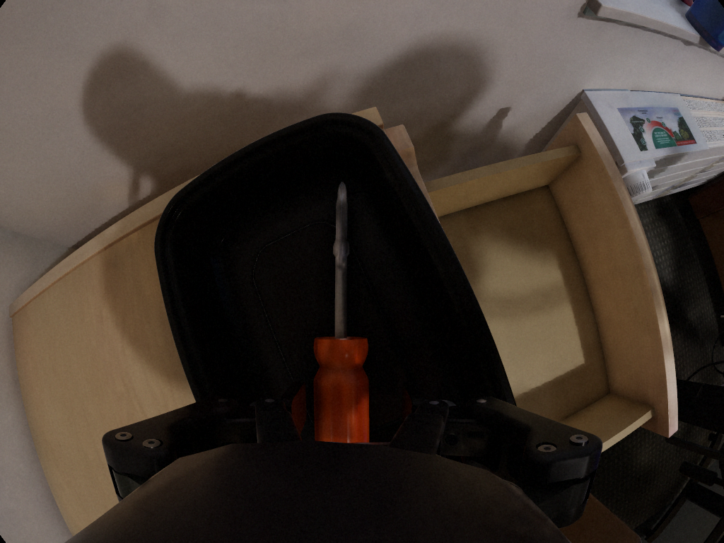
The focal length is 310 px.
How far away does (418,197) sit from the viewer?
14.1 cm

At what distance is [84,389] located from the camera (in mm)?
196

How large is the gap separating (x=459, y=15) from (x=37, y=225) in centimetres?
59.2

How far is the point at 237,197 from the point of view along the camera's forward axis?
0.177m

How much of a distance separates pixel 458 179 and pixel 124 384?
35.3cm

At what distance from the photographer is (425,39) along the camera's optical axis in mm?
227

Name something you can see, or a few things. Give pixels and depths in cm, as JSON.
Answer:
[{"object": "orange screwdriver", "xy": [333, 357], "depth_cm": 14.8}]

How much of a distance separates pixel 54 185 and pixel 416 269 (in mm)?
418

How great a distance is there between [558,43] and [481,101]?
132mm

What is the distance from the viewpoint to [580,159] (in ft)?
0.903

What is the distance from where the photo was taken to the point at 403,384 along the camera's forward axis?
0.488 feet

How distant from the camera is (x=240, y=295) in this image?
188 millimetres

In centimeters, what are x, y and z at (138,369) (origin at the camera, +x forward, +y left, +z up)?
(19.2, 17.8, -7.8)

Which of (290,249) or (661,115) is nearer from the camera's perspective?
(290,249)

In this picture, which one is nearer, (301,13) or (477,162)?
(301,13)

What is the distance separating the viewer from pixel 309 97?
27.8cm

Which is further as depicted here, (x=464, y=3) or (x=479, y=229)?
(x=479, y=229)

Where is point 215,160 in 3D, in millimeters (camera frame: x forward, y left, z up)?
(330, 179, 136)
